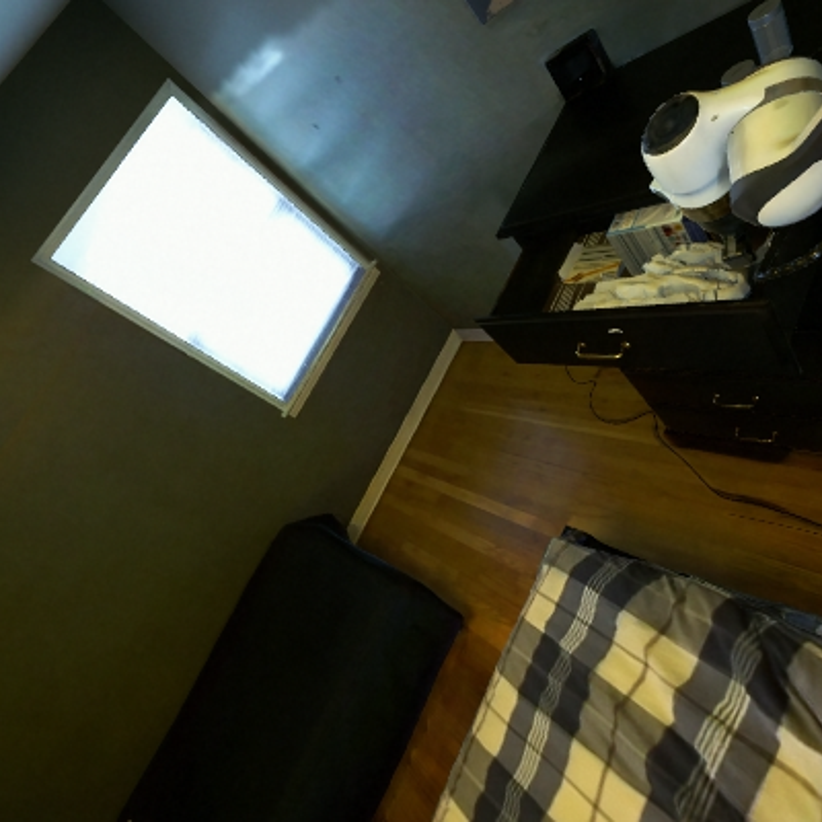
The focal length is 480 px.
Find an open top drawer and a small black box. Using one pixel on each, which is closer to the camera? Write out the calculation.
Open top drawer: pixel (734, 344), depth ≈ 76.8 cm
Small black box: pixel (576, 72), depth ≈ 120.2 cm
Compare the depths: 76.8 < 120.2
Closer to the camera: open top drawer
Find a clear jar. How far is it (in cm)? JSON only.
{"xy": [765, 42], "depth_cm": 80.1}
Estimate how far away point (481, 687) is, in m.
1.895
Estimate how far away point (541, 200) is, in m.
1.134
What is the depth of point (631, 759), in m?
0.952
